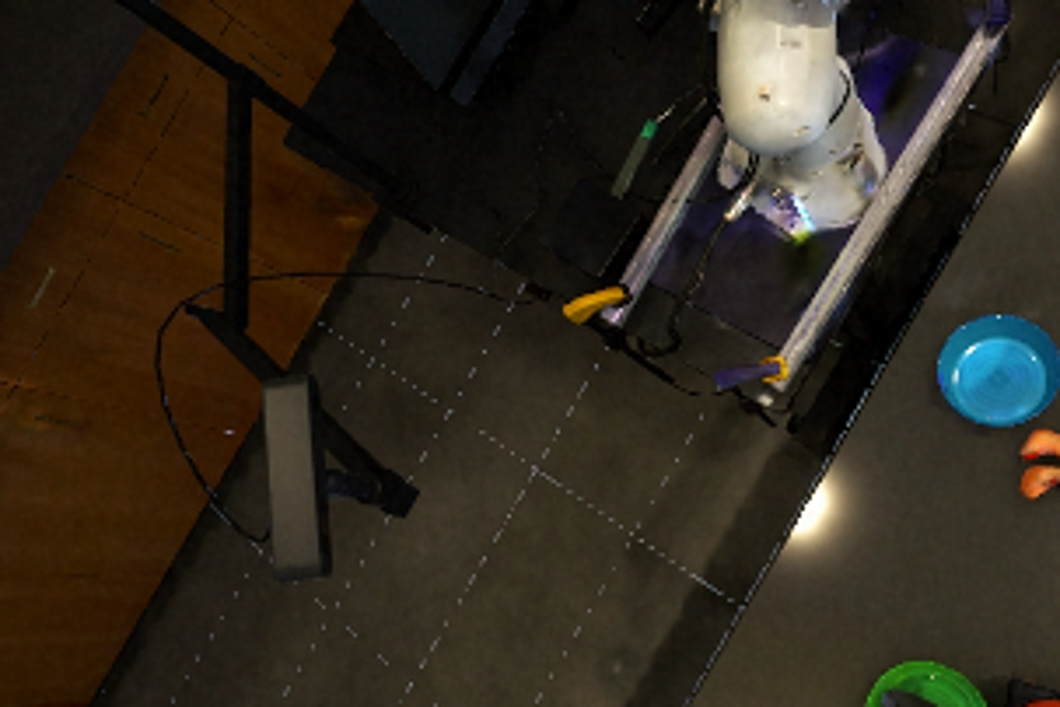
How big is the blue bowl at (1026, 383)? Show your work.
Real size ≈ 11.9 cm
Edges: (998, 315), (998, 426)
Size in pixels = 426 − 315 = 111 px
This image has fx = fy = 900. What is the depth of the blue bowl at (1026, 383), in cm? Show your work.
Depth = focal length × real size ÷ size in pixels = 900 × 11.9 ÷ 111 = 96.5 cm
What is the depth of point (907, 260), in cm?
186.7
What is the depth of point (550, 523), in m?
2.148
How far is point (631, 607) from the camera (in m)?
2.027
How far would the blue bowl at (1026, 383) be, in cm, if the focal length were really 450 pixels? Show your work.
Depth = focal length × real size ÷ size in pixels = 450 × 11.9 ÷ 111 = 48.2 cm
